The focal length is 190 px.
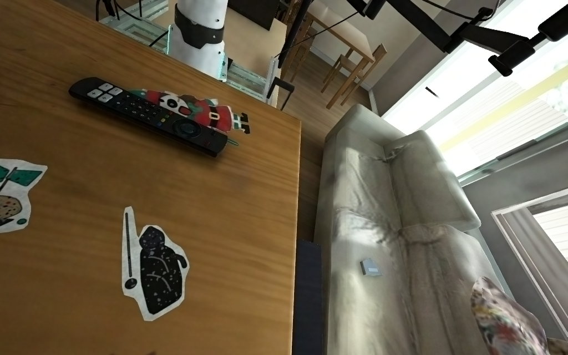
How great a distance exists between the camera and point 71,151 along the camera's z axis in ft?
0.584

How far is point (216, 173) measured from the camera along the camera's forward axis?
0.234 meters

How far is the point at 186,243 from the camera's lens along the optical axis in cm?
18.0

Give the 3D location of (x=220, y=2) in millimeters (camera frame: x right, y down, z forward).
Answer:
(-149, -411, 446)

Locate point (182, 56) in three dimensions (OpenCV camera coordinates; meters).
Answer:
(-0.276, -0.330, 0.518)

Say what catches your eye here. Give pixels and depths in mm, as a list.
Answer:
- black remote control [127,106]: 210 mm
- flowered pillow [511,319]: 686 mm
- blue-grey block [368,267]: 909 mm

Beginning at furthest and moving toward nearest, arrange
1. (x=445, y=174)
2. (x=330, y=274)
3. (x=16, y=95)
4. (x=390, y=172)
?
(x=390, y=172)
(x=445, y=174)
(x=330, y=274)
(x=16, y=95)

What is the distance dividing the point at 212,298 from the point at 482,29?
2.066 ft

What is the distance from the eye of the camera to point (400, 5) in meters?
0.416

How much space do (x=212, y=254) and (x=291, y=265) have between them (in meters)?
0.087

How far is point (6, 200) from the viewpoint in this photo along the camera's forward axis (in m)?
0.142

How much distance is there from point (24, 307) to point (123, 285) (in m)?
0.049

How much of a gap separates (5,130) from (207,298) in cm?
22.8

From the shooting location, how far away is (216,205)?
21.2 cm

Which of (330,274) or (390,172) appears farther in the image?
(390,172)

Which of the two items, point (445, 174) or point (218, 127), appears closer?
point (218, 127)

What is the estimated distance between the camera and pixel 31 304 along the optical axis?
0.123 m

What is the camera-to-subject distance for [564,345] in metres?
0.750
